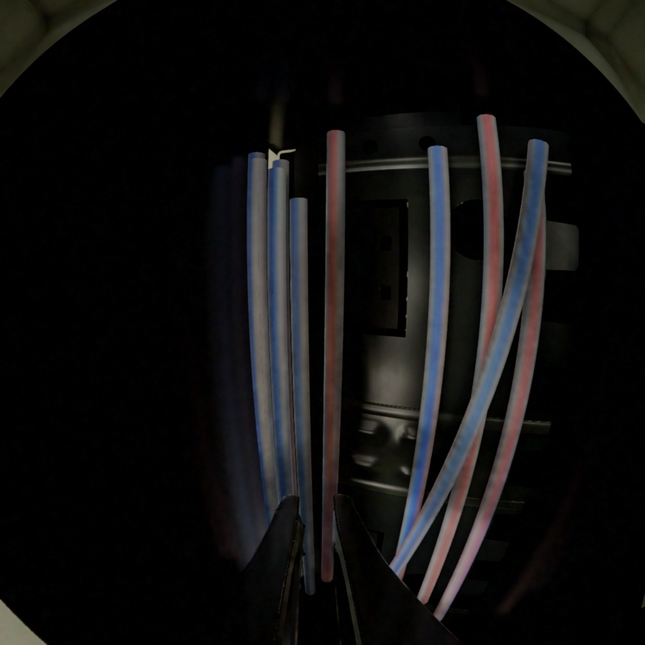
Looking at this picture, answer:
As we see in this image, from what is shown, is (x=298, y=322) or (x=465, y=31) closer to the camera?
(x=465, y=31)

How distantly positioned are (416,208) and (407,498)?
9.6cm

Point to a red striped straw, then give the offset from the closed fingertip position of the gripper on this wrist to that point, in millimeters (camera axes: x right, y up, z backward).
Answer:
(333, 291), offset (5, 66, -8)

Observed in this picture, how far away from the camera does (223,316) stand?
0.296 ft

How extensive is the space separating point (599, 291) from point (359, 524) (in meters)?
0.087

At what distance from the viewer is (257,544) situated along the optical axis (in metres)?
0.112

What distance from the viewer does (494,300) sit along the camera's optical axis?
0.077m

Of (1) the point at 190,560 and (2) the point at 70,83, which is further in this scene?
(1) the point at 190,560

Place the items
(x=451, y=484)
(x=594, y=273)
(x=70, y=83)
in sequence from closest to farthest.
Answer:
(x=70, y=83) < (x=594, y=273) < (x=451, y=484)

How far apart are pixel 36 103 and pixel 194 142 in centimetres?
4.5

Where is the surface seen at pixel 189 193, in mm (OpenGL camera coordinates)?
(-33, 32, -70)

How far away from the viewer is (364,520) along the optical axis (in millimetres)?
113

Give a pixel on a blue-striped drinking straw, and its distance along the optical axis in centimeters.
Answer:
(274, 229), 9.4 centimeters

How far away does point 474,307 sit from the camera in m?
0.085

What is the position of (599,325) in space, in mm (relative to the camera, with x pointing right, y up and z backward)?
(72, -1, -61)

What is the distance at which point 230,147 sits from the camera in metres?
0.085

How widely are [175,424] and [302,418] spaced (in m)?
0.050

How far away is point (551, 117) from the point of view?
66 millimetres

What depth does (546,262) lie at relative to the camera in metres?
0.074
